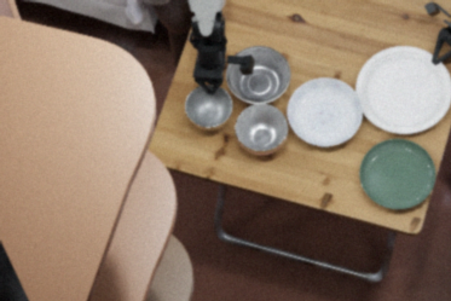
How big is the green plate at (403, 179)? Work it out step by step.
Actual size ~ 17.9 cm
Edges: (359, 174), (434, 174)
Size in the image = 434 - 359 = 75 px
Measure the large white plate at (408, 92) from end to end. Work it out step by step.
Actual size ~ 22.8 cm
Edges: (361, 105), (449, 74)
Size in the image = sqrt((449 - 361)**2 + (105 - 74)**2) = 93 px
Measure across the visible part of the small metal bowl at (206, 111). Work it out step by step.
Actual size ~ 11.1 cm
Edges: (185, 108), (231, 108)
Size in the image = 231 - 185 = 46 px
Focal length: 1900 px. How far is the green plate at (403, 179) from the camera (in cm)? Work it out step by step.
Distance = focal length * actual size / size in the image = 1900 * 17.9 / 75 = 453.5 cm
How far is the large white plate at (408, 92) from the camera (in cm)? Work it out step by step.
Distance = focal length * actual size / size in the image = 1900 * 22.8 / 93 = 465.8 cm
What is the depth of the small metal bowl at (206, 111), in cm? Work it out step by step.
Distance = focal length * actual size / size in the image = 1900 * 11.1 / 46 = 458.5 cm
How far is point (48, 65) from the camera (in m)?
3.172
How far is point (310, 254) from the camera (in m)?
5.165
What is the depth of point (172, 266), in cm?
392.7
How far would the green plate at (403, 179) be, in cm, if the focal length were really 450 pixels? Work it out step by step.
Distance = focal length * actual size / size in the image = 450 * 17.9 / 75 = 107.4 cm
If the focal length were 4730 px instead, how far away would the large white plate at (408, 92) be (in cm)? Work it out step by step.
Distance = focal length * actual size / size in the image = 4730 * 22.8 / 93 = 1159.6 cm
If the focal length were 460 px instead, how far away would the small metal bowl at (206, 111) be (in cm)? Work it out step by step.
Distance = focal length * actual size / size in the image = 460 * 11.1 / 46 = 111.0 cm
